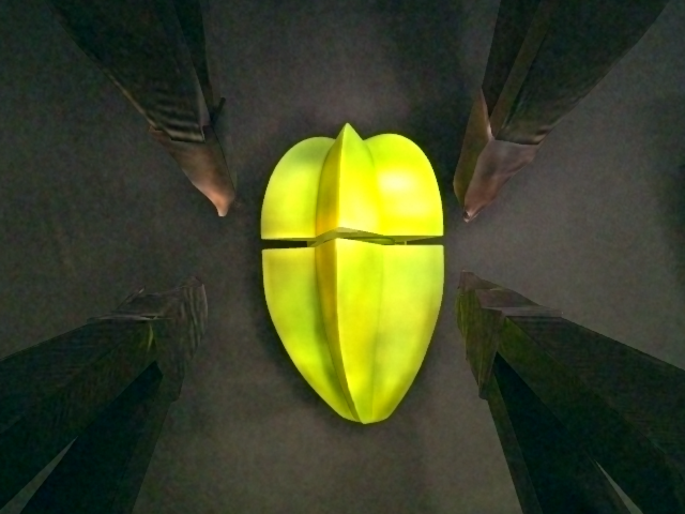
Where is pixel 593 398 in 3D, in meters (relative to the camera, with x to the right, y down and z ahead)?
(0.035, 0.020, 0.067)

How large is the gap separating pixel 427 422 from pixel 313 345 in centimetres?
5.1

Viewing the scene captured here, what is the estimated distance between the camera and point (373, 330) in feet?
0.402

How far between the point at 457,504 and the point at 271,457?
0.061 metres

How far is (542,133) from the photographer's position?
0.385 ft

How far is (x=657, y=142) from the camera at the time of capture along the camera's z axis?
159 mm

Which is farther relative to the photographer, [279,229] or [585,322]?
[585,322]

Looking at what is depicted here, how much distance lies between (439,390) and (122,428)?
9.5 centimetres

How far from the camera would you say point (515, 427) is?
9.5cm

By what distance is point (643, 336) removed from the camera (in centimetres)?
15.6

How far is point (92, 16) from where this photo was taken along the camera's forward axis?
9.1 centimetres

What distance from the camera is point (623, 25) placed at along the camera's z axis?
0.303 feet

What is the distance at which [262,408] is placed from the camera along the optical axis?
0.153 meters

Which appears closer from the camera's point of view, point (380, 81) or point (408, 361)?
point (408, 361)

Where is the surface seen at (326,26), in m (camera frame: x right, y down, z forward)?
(-0.005, -0.076, 0.160)

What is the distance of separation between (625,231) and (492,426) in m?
0.077

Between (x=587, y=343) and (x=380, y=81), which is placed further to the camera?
(x=380, y=81)
